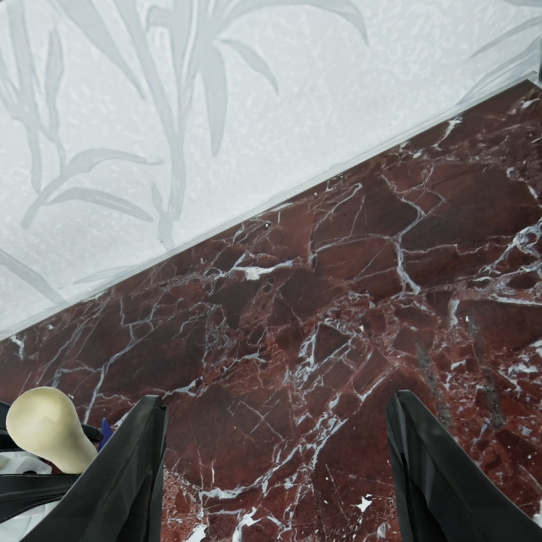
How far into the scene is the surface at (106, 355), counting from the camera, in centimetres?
Somewhere near 57.6 centimetres.
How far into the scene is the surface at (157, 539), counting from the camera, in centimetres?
9.6 centimetres, roughly.
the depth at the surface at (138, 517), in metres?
It's 0.091 metres away.
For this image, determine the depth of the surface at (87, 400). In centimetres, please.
That's 54.4 centimetres.
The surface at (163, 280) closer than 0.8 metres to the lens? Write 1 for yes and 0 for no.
1
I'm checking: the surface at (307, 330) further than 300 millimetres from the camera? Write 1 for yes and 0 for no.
1
